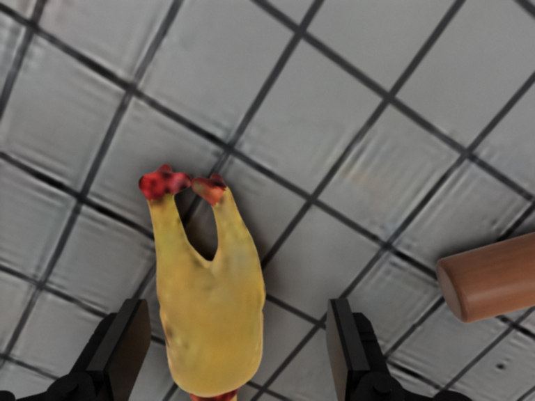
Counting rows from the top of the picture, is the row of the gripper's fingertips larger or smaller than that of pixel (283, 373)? Smaller
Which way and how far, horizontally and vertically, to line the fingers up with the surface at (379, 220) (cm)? Right 5.7 cm / up 3.3 cm
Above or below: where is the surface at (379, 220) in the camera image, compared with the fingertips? Above
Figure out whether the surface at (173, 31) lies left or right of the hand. Left
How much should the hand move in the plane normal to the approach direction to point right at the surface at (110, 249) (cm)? Left 5.3 cm / up 2.1 cm
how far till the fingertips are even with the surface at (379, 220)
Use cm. About 1.8 cm
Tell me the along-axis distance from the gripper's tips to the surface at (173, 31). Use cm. About 1.7 cm
